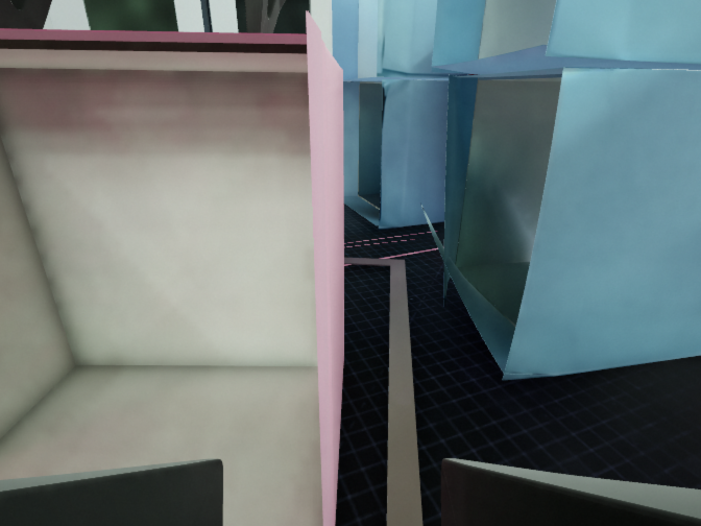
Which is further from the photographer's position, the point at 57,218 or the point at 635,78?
the point at 57,218

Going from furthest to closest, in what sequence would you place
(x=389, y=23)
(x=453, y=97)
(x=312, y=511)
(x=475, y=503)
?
(x=389, y=23), (x=453, y=97), (x=312, y=511), (x=475, y=503)

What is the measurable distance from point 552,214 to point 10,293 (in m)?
0.248

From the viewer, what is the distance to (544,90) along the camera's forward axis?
1.007ft

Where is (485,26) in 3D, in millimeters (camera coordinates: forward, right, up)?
(296, 100, 173)

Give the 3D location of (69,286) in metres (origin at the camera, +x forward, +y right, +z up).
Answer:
(0.212, -0.145, -0.012)

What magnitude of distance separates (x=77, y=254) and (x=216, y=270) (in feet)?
0.224

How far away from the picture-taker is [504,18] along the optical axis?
29.5cm

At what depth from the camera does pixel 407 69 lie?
1.329 ft

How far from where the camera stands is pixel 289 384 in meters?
0.215

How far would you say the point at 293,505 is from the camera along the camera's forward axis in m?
0.152

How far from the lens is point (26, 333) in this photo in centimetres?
19.7

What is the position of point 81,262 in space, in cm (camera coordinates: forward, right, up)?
(20.7, -13.5, 0.0)

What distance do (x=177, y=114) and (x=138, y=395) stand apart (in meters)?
0.139

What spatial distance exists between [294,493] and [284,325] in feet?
0.280

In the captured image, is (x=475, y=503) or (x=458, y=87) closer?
(x=475, y=503)

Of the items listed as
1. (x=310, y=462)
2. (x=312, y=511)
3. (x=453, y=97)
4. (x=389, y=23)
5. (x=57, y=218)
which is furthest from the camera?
(x=389, y=23)

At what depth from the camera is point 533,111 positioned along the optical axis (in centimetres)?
31.2

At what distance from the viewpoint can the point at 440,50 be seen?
30.1 cm

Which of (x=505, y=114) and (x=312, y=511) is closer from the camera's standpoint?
(x=312, y=511)

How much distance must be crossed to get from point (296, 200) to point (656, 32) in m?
0.168

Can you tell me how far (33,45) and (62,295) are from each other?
0.546 feet

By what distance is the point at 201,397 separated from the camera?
0.678ft
